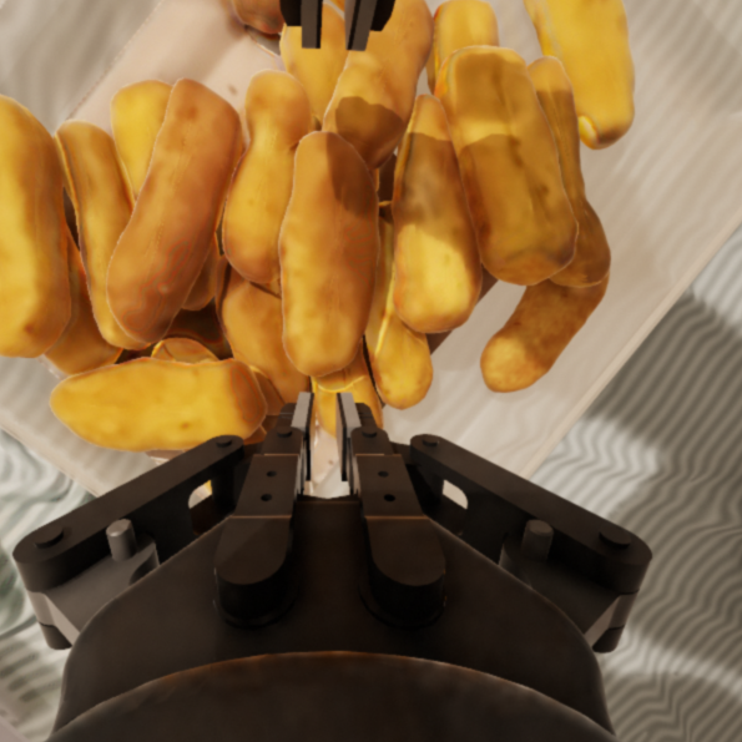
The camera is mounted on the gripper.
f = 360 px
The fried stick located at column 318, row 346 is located 0.04 meters from the end effector's fingertips.
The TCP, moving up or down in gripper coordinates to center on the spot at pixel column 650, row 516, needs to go 0.11 meters down.
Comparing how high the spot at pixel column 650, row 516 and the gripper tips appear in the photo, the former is lower.
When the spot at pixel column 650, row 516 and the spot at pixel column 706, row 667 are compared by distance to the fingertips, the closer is the spot at pixel column 650, row 516.
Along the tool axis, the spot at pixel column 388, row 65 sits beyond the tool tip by 0.07 meters.
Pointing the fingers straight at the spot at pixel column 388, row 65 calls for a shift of 0.03 meters to the right and 0.15 meters up.
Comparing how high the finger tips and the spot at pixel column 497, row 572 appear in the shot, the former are higher.
